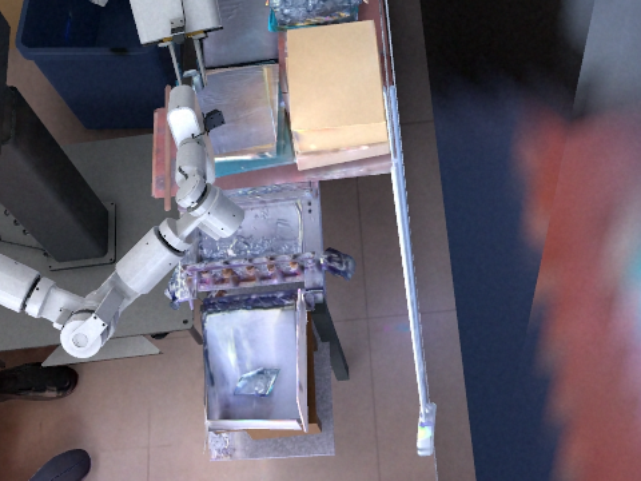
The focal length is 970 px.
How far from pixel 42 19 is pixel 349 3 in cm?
95.7

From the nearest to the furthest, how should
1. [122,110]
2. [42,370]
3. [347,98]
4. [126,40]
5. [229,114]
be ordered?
[347,98] < [229,114] < [42,370] < [122,110] < [126,40]

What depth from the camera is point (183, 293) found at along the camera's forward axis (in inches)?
82.29

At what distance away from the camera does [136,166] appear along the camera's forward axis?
101.59 inches

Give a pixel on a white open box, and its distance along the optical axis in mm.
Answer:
[302, 374], 1984 mm

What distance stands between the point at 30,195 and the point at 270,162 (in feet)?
1.763

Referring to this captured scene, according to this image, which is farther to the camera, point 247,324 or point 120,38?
point 120,38

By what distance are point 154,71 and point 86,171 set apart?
334 millimetres

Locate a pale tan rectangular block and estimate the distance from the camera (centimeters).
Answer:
(337,79), 207.0 centimeters

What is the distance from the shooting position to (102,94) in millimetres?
2794

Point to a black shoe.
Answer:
(32,388)

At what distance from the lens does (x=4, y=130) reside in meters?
1.937

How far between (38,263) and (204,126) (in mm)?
991

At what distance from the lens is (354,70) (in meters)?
2.073

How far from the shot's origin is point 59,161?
7.214 feet

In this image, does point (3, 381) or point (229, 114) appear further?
point (3, 381)

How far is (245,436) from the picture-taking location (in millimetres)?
2204

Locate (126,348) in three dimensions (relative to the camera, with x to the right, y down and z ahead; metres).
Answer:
(-0.507, 0.281, 2.535)

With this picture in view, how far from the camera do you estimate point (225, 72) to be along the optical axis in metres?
2.271

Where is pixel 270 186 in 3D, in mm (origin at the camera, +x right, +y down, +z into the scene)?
(-112, -121, 2155)
